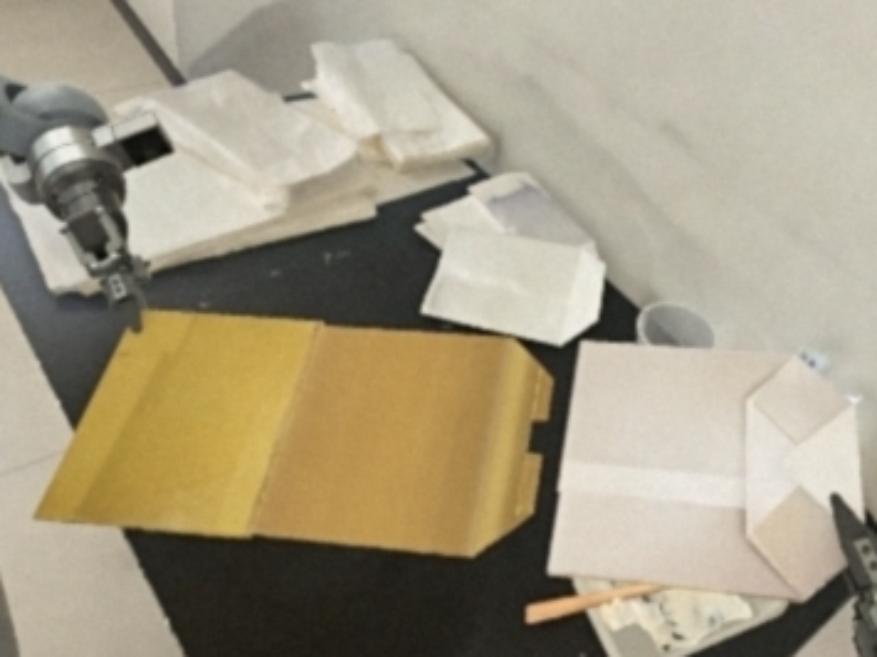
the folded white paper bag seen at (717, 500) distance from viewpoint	58 centimetres
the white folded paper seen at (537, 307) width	20 centimetres
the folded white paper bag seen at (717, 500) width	20 centimetres
